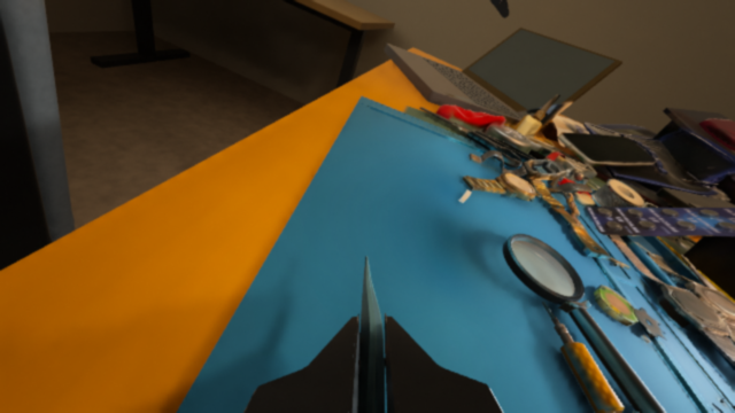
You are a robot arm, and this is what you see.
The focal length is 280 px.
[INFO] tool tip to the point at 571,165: 394 mm
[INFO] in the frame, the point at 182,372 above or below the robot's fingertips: below
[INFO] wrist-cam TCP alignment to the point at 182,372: 57 mm to the left / 22 mm down
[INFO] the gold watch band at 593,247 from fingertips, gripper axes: 184 mm to the right / 17 mm down / 156 mm forward
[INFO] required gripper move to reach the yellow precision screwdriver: 99 mm to the right / 51 mm down / 44 mm forward
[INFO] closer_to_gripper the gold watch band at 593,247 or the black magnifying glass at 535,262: the black magnifying glass
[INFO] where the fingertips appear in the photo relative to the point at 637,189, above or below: below
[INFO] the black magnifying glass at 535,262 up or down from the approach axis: down
